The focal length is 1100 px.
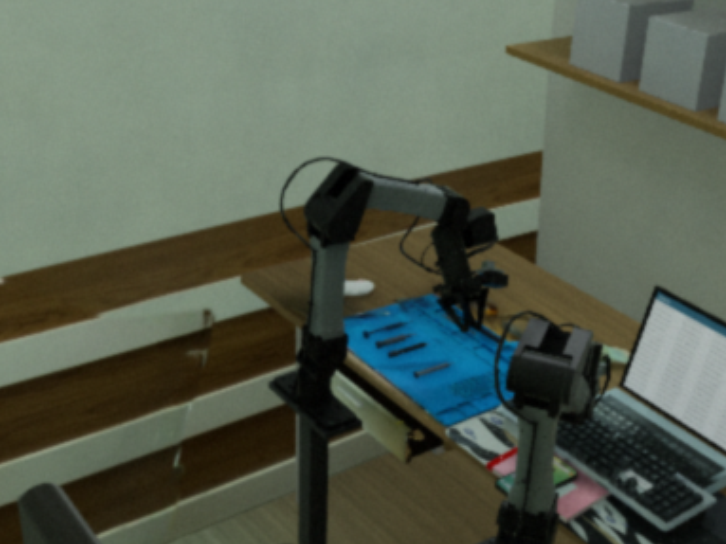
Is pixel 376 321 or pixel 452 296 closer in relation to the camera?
pixel 452 296

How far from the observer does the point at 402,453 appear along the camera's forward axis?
2136mm

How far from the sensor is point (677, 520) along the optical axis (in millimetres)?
1773

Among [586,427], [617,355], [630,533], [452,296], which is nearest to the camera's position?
[630,533]

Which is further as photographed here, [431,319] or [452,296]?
[431,319]

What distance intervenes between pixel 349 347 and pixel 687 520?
813 mm

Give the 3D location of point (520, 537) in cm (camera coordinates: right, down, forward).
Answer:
(23.8, 40.3, 164.2)

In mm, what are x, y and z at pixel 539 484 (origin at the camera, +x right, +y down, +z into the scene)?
(254, 307, 1563)

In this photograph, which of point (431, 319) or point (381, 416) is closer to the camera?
point (381, 416)

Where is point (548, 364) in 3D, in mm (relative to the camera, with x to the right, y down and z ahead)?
(253, 127, 1474)

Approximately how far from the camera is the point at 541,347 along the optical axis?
1541mm

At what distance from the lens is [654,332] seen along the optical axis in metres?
2.090

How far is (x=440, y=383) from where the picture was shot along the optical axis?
220.0 cm

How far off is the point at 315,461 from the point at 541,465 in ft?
2.304

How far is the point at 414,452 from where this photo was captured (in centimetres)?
214.2

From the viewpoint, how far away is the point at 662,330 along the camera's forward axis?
2076 millimetres

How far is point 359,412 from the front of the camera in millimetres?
2239

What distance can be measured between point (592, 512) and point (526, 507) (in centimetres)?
31.3

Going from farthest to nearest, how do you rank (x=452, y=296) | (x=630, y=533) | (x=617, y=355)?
(x=617, y=355)
(x=452, y=296)
(x=630, y=533)

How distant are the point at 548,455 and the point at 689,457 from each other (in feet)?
1.711

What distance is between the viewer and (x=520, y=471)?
156.6cm

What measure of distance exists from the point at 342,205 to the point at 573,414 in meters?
0.540

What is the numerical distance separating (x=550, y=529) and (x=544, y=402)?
226 millimetres
